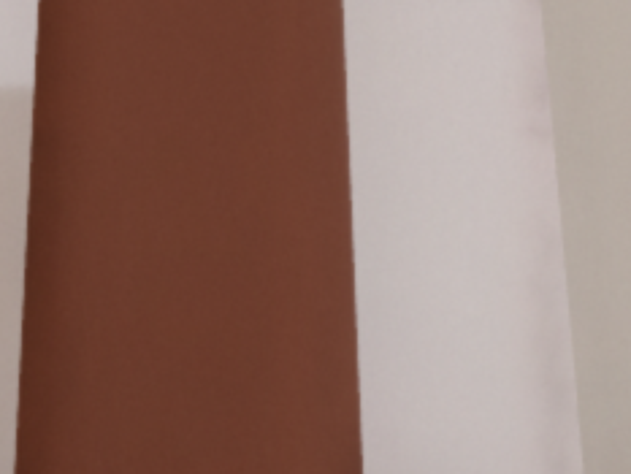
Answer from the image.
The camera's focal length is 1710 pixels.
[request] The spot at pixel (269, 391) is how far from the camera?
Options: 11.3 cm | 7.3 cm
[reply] 11.3 cm
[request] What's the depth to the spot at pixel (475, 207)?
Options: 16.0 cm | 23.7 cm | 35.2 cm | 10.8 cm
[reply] 16.0 cm
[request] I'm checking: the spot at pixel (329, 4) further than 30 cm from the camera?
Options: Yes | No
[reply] No
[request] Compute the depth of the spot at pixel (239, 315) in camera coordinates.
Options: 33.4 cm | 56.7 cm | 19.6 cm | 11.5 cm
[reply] 11.5 cm
